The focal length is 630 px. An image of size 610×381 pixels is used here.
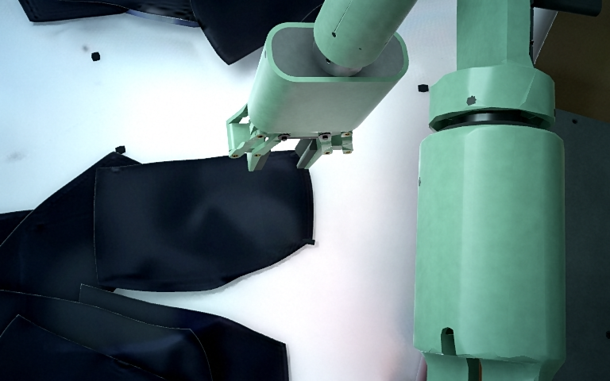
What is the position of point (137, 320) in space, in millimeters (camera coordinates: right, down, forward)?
(-167, 130, 631)

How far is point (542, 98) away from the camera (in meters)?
0.266

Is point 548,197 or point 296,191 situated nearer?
point 548,197

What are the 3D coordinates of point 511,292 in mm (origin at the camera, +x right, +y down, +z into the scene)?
(80, 39, 244)

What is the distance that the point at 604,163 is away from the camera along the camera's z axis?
3.489 ft

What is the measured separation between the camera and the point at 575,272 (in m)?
1.001

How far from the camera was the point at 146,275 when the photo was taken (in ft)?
2.105

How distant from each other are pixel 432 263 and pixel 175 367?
414mm

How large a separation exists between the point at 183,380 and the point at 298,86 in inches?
13.12

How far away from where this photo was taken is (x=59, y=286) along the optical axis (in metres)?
0.644

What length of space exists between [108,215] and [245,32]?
0.835ft

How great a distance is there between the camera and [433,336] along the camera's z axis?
0.839ft

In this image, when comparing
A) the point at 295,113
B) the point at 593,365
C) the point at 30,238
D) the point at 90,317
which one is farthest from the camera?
the point at 593,365

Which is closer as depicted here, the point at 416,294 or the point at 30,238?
the point at 416,294

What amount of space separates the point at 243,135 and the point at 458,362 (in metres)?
0.326

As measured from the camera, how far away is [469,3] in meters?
0.307

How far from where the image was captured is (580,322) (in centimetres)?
97.4

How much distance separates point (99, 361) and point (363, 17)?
1.372ft

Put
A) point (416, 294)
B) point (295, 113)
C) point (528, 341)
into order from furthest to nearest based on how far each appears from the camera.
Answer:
point (295, 113), point (416, 294), point (528, 341)

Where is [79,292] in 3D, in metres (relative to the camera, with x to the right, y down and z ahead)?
(-0.229, 0.104, 0.643)

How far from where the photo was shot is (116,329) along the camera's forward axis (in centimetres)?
61.8

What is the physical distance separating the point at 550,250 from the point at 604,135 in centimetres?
93.4

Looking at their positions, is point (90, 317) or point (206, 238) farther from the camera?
point (206, 238)
